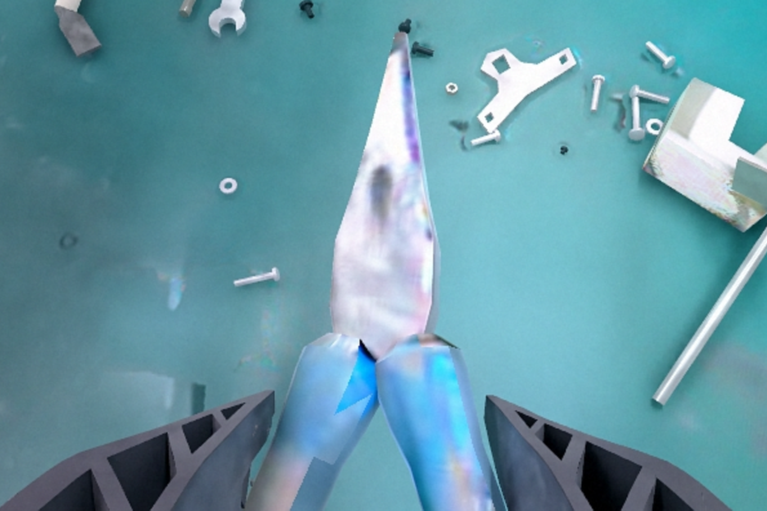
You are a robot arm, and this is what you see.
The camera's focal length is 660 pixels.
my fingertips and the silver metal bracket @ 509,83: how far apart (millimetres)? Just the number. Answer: 216
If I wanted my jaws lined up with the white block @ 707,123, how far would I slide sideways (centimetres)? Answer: right 12.7
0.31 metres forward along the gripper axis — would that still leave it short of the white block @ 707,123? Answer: nope
